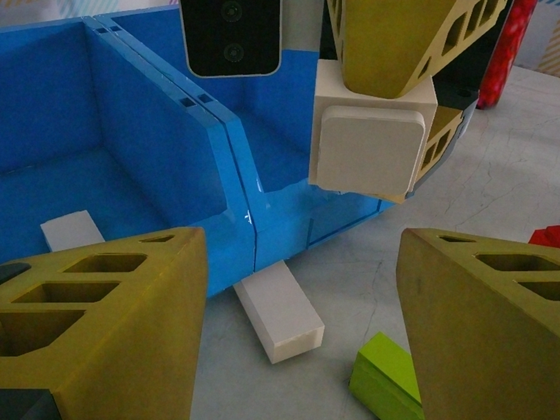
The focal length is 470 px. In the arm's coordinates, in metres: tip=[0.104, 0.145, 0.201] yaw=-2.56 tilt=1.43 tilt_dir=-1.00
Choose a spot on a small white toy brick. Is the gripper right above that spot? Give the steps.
Small white toy brick: pixel (343, 127)
Going straight down, the gripper lands: below the image
Error right in the image ≈ 0.011 m
Error up in the image ≈ 0.036 m
Image right, in the arm's axes = (cos(yaw), sin(yaw)) = (cos(-2.56), sin(-2.56)) = (-0.836, -0.549)
Image up, in the arm's axes = (-sin(yaw), cos(yaw)) = (0.549, -0.836)
Move = error right · image right + error up · image up = 0.011 · (-0.836, -0.549) + 0.036 · (0.549, -0.836) = (0.011, -0.036) m
Goal = tip + move = (0.104, 0.145) + (0.011, -0.036) = (0.115, 0.109) m
Length of the move = √(0.011² + (-0.036)²) = 0.038 m
Lined up (within 0.02 m)? 0.038 ≥ 0.02, so no
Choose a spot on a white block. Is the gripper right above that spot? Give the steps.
White block: pixel (286, 335)
Going straight down, the gripper lands: below the image
Error right in the image ≈ 0.008 m
Error up in the image ≈ 0.083 m
Image right, in the arm's axes = (cos(yaw), sin(yaw)) = (cos(-2.56), sin(-2.56)) = (-0.836, -0.549)
Image up, in the arm's axes = (-sin(yaw), cos(yaw)) = (0.549, -0.836)
Move = error right · image right + error up · image up = 0.008 · (-0.836, -0.549) + 0.083 · (0.549, -0.836) = (0.039, -0.074) m
Goal = tip + move = (0.104, 0.145) + (0.039, -0.074) = (0.143, 0.071) m
Length of the move = √(0.039² + (-0.074)²) = 0.084 m
Lined up (within 0.02 m)? 0.084 ≥ 0.02, so no
